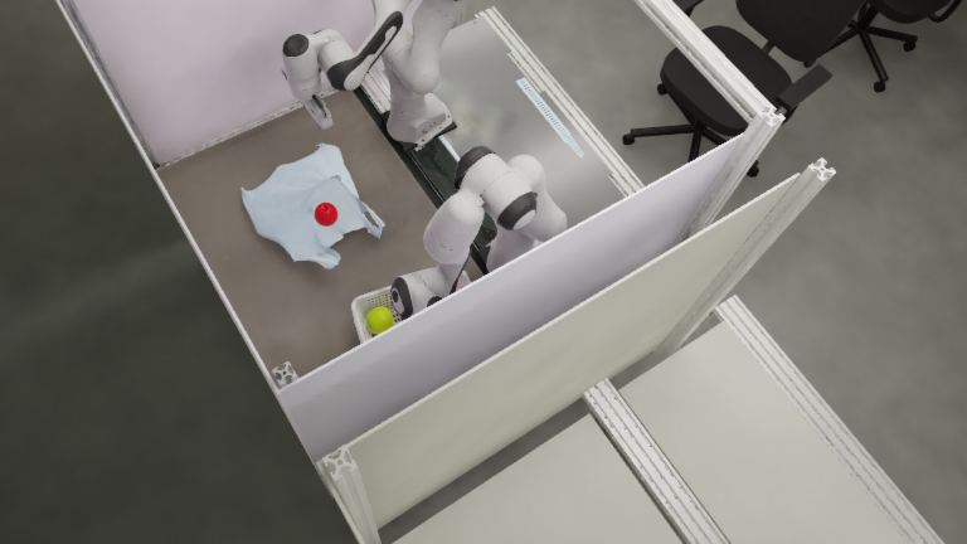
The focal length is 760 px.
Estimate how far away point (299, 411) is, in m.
1.360
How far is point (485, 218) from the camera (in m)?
2.461
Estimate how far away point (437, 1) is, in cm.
212.9
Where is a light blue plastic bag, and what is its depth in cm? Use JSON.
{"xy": [277, 204], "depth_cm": 233.6}
